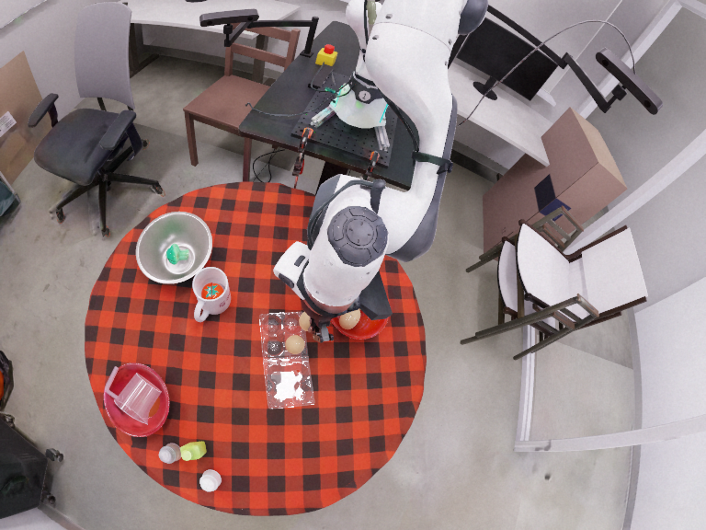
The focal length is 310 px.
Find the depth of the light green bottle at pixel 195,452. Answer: Approximately 48.4 cm.
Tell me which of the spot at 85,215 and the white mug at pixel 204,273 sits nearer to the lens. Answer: That would be the white mug at pixel 204,273.
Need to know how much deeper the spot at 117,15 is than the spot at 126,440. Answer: Something like 28.7 cm.
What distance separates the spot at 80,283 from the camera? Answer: Estimated at 121.3 cm.
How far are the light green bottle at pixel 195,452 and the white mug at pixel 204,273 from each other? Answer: 39.2 cm
